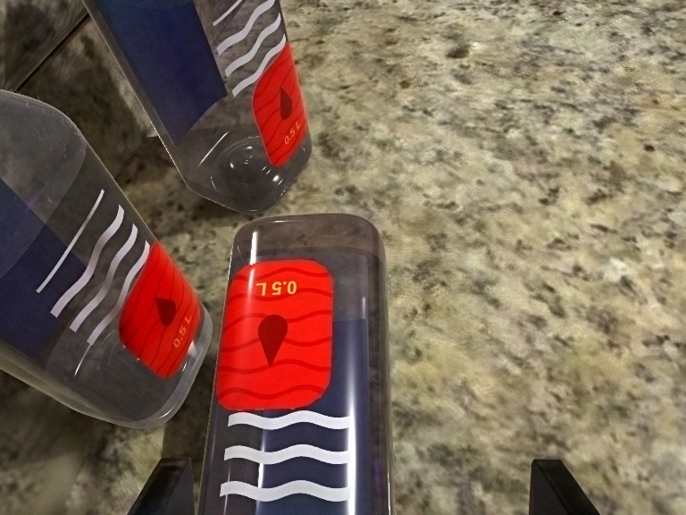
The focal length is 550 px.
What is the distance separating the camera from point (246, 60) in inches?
8.42

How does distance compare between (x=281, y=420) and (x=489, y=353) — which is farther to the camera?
(x=489, y=353)

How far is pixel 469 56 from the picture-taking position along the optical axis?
330 millimetres

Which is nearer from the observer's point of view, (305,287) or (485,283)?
(305,287)

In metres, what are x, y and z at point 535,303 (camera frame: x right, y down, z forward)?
(0.086, 0.021, 0.245)

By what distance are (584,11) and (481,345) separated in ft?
0.767

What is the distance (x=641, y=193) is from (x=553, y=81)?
0.086 m

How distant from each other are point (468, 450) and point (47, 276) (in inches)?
6.40

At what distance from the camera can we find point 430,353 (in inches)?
9.38

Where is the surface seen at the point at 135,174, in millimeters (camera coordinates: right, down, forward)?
(-118, -47, 311)

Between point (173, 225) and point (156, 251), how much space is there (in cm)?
10.0

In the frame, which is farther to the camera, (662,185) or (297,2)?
(297,2)

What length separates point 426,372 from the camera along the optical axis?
234 mm

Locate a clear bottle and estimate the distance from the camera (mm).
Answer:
(281, 425), 167 mm

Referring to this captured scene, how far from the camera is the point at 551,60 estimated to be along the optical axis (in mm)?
321

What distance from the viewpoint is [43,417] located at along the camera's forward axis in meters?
0.243

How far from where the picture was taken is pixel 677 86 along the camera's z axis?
30.0 centimetres

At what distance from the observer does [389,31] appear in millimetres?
350
